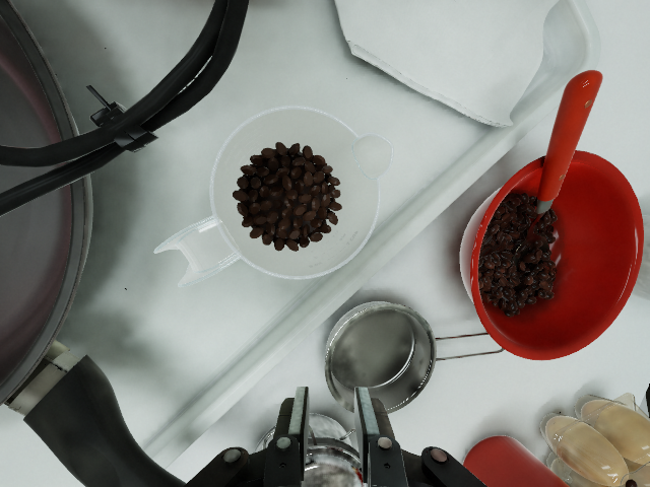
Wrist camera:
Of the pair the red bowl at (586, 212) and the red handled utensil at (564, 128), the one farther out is the red bowl.
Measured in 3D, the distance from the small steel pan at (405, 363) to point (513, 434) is 16.7 cm.
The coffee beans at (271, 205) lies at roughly 18.9 cm from the camera.
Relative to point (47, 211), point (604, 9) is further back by 7.8 cm.
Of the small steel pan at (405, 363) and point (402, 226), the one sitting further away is the small steel pan at (405, 363).
